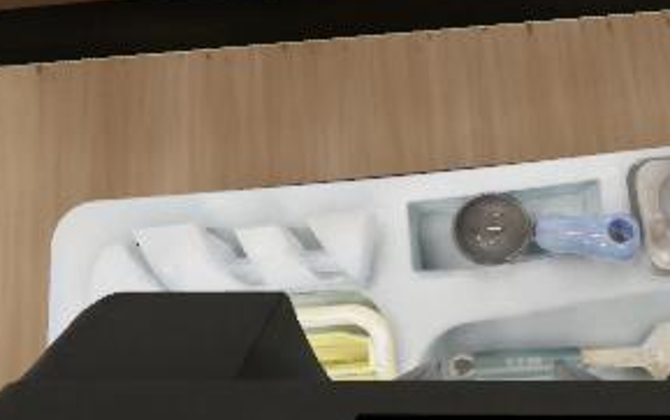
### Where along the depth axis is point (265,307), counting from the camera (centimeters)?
6 cm.

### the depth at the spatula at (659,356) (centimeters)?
27 cm.

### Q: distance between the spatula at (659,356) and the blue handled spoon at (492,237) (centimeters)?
12 cm.

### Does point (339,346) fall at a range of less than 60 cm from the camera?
Yes.

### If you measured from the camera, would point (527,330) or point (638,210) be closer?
Point (638,210).

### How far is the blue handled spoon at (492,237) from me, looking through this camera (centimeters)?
26 cm.

